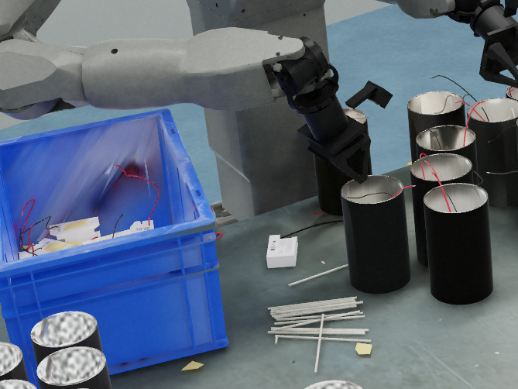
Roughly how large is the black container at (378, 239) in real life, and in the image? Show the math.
True span ~ 18.2 cm
Opposite edges: (377, 174), (377, 293)
Apparent span = 293 - 174 = 119 px
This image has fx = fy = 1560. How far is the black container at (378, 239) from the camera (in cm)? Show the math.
Distance from the camera = focal length * true span / apparent span = 1560 * 18.2 / 119 = 238.6 cm
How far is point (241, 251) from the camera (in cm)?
254.4
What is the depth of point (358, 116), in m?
2.62
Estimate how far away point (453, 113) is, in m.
2.57
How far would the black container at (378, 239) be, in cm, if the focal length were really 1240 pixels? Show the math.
Distance from the camera = focal length * true span / apparent span = 1240 * 18.2 / 119 = 189.6 cm
